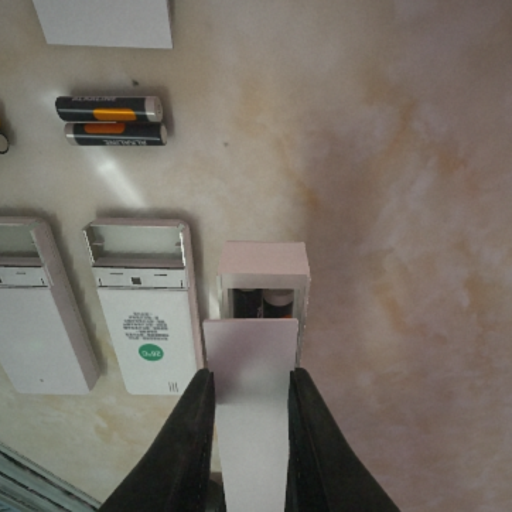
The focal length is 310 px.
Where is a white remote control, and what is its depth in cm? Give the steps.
Pixel: (140, 321)
Endpoints: (103, 309), (196, 300)
Size in pixels = √((196 - 103)² + (309 - 300)²) = 93 px
Actual size ≈ 5.3 cm
Distance from the camera = focal length × actual size / size in pixels = 310 × 5.3 / 93 = 17.7 cm
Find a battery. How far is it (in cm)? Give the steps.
Pixel: (119, 136)
Endpoints: (65, 133), (166, 133)
Size in pixels = 166 - 65 = 101 px
Actual size ≈ 4.4 cm
Distance from the camera = focal length × actual size / size in pixels = 310 × 4.4 / 101 = 13.5 cm
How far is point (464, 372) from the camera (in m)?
0.232
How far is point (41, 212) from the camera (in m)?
0.167
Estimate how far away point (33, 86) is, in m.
0.138
